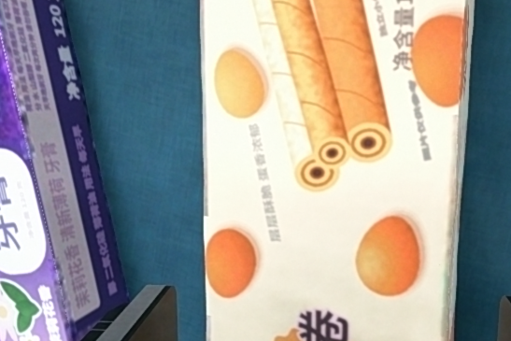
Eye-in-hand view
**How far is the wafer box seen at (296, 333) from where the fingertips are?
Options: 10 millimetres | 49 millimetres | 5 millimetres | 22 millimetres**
49 millimetres

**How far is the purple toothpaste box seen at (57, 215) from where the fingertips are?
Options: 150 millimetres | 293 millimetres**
150 millimetres

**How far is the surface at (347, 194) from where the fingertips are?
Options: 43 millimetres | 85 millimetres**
43 millimetres

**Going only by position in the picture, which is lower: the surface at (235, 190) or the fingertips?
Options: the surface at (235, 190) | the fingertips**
the fingertips

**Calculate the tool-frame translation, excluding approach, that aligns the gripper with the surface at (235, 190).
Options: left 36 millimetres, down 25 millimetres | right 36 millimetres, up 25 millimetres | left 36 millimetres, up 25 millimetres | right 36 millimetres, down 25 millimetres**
left 36 millimetres, up 25 millimetres

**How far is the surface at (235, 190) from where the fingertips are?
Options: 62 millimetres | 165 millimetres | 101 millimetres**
62 millimetres

